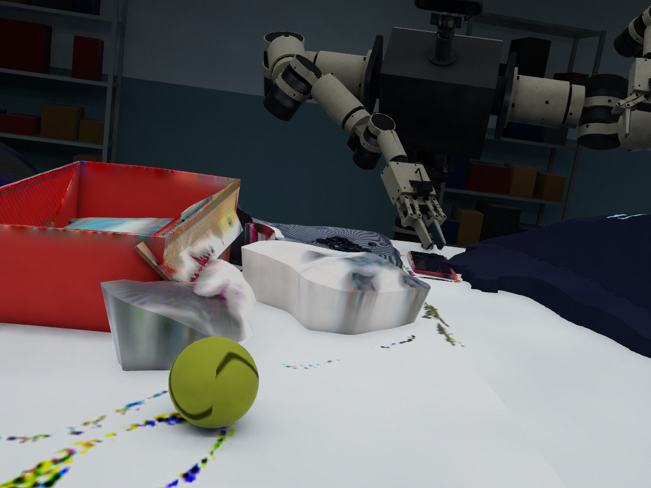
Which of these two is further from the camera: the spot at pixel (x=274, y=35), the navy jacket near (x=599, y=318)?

spot at pixel (x=274, y=35)

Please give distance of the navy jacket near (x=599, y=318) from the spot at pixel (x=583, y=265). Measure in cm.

19

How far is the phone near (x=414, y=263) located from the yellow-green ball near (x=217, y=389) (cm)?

74

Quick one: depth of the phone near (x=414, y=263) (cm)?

122

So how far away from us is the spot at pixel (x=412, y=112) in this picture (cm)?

181

